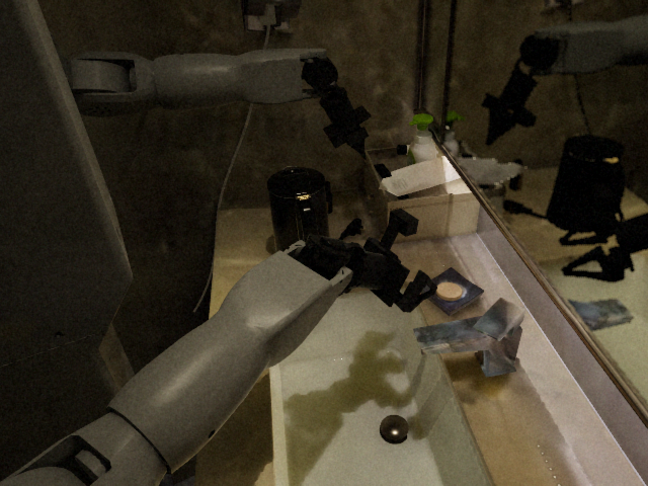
From the look of it, the surface at [327, 224] is 102.0 cm from the camera.
From the look of it, the white strip at [439, 172] is 106.5 cm from the camera.
From the look of it, the surface at [575, 42] is 53.5 cm from the camera.
From the look of it, the white soap bottle at [420, 152] is 105.6 cm from the camera.
From the look of it, the surface at [211, 347] is 53.5 cm from the camera.
From the look of it, the surface at [442, 82] is 100.3 cm from the camera.
Of the surface at [424, 59] and the dark soap dish at [474, 293], the lower depth value goes to the dark soap dish at [474, 293].
In this image, the depth of the surface at [392, 177] is roughly 101.9 cm.
